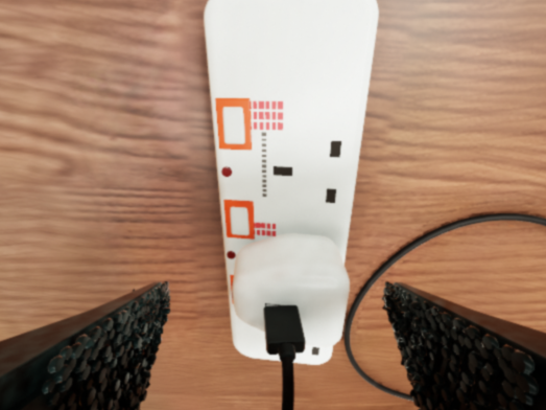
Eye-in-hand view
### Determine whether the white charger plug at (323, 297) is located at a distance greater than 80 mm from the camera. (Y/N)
Y

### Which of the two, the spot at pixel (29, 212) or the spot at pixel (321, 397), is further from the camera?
It's the spot at pixel (321, 397).

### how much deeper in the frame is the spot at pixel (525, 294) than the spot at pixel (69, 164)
Something like 54 mm.

